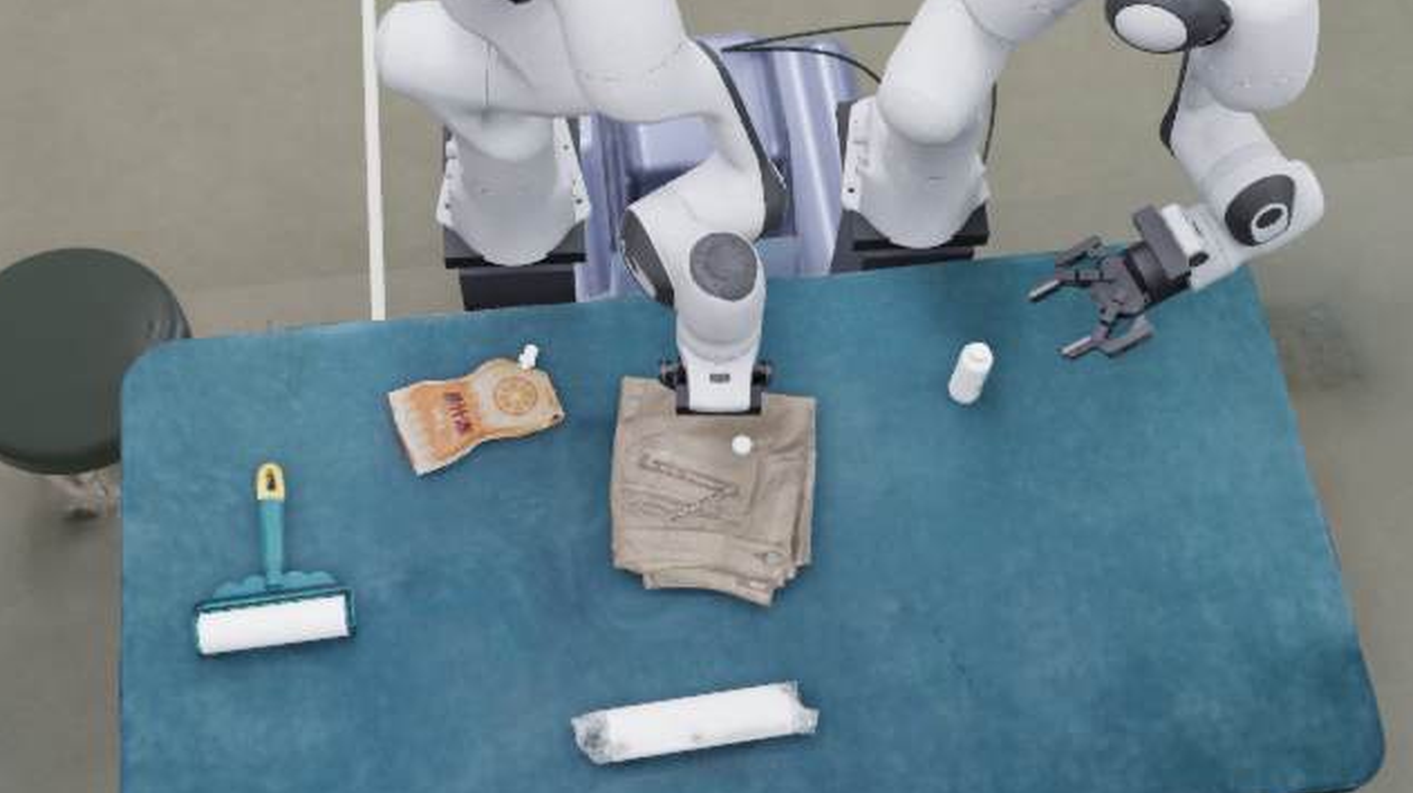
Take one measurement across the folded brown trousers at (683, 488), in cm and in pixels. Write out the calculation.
Actual size ≈ 23.3 cm
Endpoints: (611, 480), (812, 504)
Size in the image = sqrt((812 - 611)^2 + (504 - 480)^2) = 202 px
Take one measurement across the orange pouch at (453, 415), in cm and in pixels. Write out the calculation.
Actual size ≈ 18.1 cm
Endpoints: (400, 435), (548, 381)
Size in the image = sqrt((548 - 400)^2 + (435 - 381)^2) = 158 px
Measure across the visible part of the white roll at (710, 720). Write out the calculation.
Actual size ≈ 24.5 cm
Endpoints: (577, 739), (803, 707)
Size in the image = sqrt((803 - 577)^2 + (739 - 707)^2) = 228 px
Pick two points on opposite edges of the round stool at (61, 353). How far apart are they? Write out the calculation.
Actual size ≈ 31.4 cm
Endpoints: (14, 467), (105, 249)
Size in the image = sqrt((105 - 14)^2 + (467 - 249)^2) = 236 px
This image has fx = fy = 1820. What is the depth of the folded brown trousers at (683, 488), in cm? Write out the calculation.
Distance = focal length * actual size / size in the image = 1820 * 23.3 / 202 = 209.9 cm
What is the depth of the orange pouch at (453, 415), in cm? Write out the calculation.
Distance = focal length * actual size / size in the image = 1820 * 18.1 / 158 = 208.5 cm
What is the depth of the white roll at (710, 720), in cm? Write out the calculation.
Distance = focal length * actual size / size in the image = 1820 * 24.5 / 228 = 195.6 cm
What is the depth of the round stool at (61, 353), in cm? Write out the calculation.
Distance = focal length * actual size / size in the image = 1820 * 31.4 / 236 = 242.2 cm
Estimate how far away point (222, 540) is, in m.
2.046
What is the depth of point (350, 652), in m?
2.000
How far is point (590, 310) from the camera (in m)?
2.203
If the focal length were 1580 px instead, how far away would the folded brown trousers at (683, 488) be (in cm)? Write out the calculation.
Distance = focal length * actual size / size in the image = 1580 * 23.3 / 202 = 182.2 cm
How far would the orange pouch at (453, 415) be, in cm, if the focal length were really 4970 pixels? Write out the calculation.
Distance = focal length * actual size / size in the image = 4970 * 18.1 / 158 = 569.3 cm
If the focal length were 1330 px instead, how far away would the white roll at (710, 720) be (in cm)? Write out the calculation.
Distance = focal length * actual size / size in the image = 1330 * 24.5 / 228 = 142.9 cm
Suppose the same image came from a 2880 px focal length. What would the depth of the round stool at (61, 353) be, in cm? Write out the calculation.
Distance = focal length * actual size / size in the image = 2880 * 31.4 / 236 = 383.2 cm
